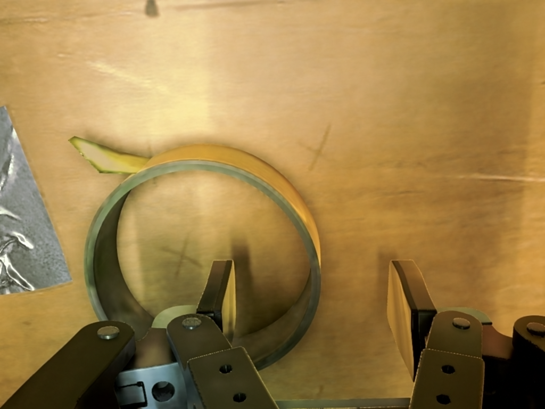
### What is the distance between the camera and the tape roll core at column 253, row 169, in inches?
Somewhere near 7.7 inches.

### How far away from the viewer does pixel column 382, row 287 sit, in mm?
Roughly 232 millimetres from the viewpoint.

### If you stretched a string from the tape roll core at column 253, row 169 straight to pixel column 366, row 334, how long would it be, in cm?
It's about 8.9 centimetres.

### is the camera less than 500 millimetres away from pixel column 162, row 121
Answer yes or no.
Yes

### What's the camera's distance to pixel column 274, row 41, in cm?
It's roughly 20.2 centimetres from the lens.

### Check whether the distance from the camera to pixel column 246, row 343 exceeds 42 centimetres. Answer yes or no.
No

